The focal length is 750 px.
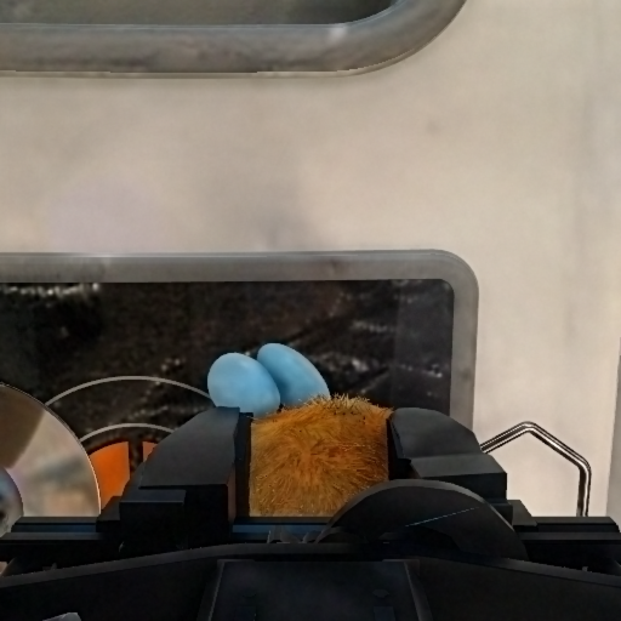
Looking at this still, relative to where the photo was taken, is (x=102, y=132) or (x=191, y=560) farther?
(x=102, y=132)

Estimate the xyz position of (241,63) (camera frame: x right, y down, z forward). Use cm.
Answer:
(-1.9, -6.8, 20.5)

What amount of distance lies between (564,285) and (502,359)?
29 millimetres

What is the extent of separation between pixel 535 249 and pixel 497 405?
0.164ft

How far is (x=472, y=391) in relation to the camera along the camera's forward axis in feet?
0.750

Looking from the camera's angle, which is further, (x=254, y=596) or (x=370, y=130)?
(x=370, y=130)

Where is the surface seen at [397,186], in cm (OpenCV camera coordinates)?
(2.5, -3.6, 21.8)

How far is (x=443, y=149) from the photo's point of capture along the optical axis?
216mm

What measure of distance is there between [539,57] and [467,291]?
69 millimetres

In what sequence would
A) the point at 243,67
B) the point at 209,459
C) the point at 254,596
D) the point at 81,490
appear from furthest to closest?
the point at 81,490, the point at 243,67, the point at 209,459, the point at 254,596

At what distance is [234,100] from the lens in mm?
211

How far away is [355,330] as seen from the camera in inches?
8.78

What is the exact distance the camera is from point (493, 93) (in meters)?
0.213

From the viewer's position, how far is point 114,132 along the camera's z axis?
212 millimetres

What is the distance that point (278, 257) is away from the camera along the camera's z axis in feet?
0.715

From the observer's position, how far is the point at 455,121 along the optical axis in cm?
21.4
